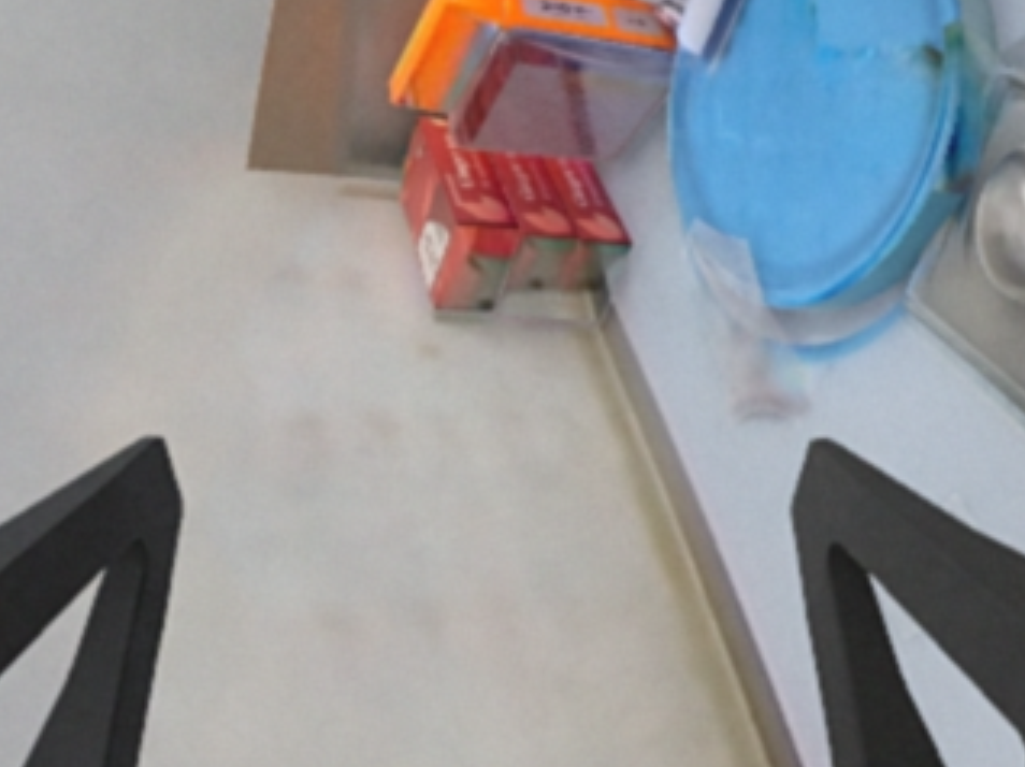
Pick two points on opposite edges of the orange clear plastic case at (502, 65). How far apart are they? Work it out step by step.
Actual span ~ 24.1 cm
Endpoints: (403, 57), (669, 80)
Apparent span = sqrt((669 - 403)**2 + (80 - 57)**2) = 267 px
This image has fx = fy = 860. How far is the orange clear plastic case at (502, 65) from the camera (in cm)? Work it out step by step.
Distance = focal length * actual span / apparent span = 860 * 24.1 / 267 = 77.6 cm
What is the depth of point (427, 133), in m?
0.872
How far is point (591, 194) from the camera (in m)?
0.882
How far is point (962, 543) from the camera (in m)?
0.077
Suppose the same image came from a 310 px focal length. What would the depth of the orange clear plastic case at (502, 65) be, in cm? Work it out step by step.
Distance = focal length * actual span / apparent span = 310 * 24.1 / 267 = 28.0 cm
